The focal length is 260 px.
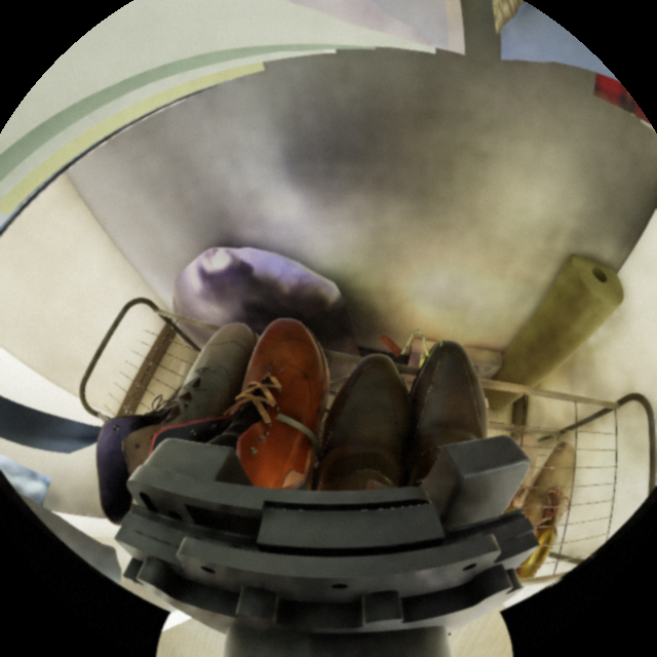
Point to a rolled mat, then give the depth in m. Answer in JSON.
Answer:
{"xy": [550, 335], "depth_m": 0.410}

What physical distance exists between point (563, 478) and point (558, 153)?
562 millimetres

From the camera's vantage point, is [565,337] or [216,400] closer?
[216,400]

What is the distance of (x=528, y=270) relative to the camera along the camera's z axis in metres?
0.407

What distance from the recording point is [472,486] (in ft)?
0.136

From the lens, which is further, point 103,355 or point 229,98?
point 103,355

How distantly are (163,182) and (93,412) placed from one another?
0.538m

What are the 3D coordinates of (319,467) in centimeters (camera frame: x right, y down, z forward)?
(-0.9, 14.9, 25.6)

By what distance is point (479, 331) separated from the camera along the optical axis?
61.0 centimetres

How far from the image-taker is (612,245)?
0.866 ft

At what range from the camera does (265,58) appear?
133 millimetres

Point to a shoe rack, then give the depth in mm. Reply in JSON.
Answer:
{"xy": [540, 393], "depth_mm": 294}

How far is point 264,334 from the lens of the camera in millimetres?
340

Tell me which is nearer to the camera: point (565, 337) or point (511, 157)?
point (511, 157)

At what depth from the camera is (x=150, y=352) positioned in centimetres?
103.5

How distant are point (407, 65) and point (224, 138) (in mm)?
326

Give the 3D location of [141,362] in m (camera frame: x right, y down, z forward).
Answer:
(-0.861, 0.158, 0.991)

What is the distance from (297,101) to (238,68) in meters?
0.123

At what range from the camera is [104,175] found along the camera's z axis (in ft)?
1.509
